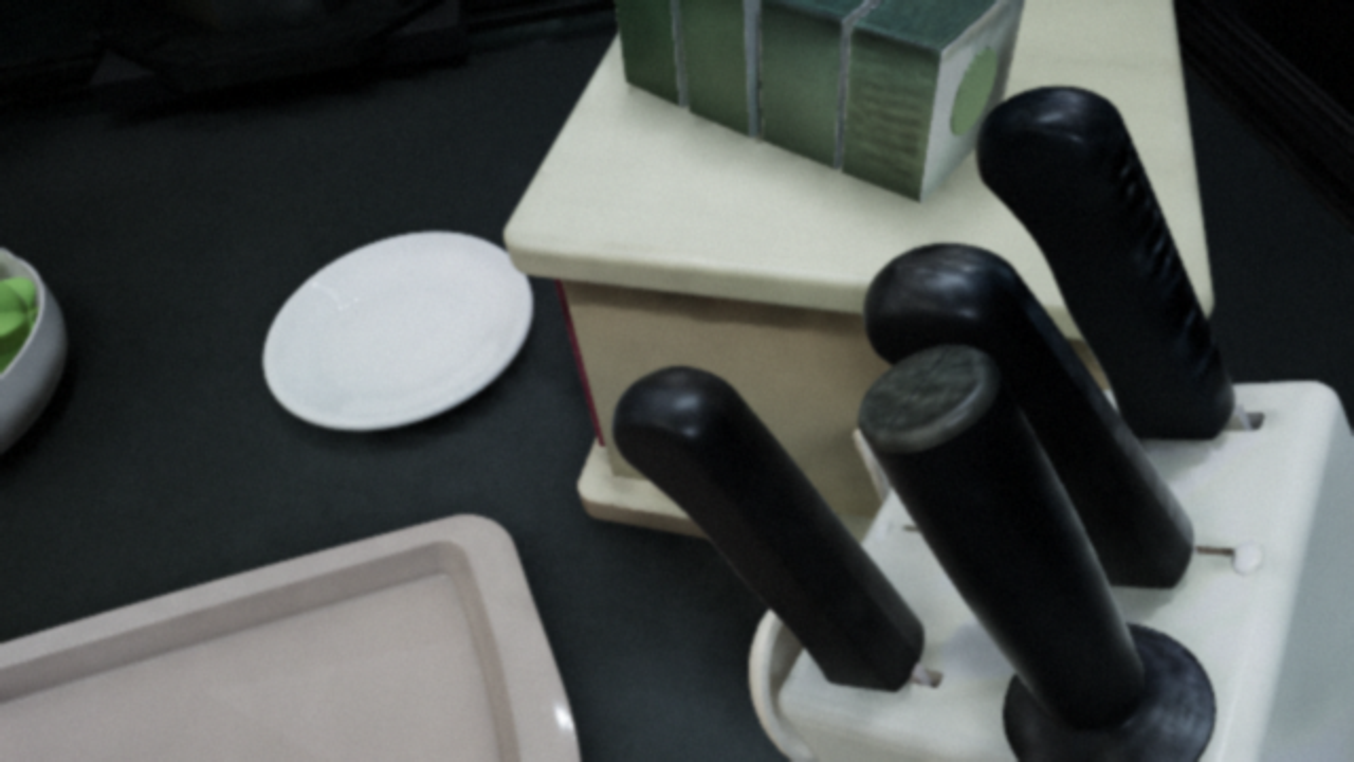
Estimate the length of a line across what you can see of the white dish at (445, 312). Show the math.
True size ~ 10.0 cm
Opposite edges: (264, 376), (530, 287)
Size in pixels = sqrt((530 - 264)**2 + (376 - 287)**2) = 280 px
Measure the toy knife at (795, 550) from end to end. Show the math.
True size ~ 5.9 cm
Opposite edges: (637, 378), (919, 685)
Size in pixels = sqrt((919 - 637)**2 + (685 - 378)**2) = 417 px
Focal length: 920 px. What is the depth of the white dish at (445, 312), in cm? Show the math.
Depth = focal length * true size / size in pixels = 920 * 10.0 / 280 = 32.9 cm
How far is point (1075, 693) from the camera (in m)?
0.101
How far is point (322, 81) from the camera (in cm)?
48.4
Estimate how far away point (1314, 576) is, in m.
0.118
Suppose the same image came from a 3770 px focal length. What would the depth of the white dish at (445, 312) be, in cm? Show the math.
Depth = focal length * true size / size in pixels = 3770 * 10.0 / 280 = 134.6 cm
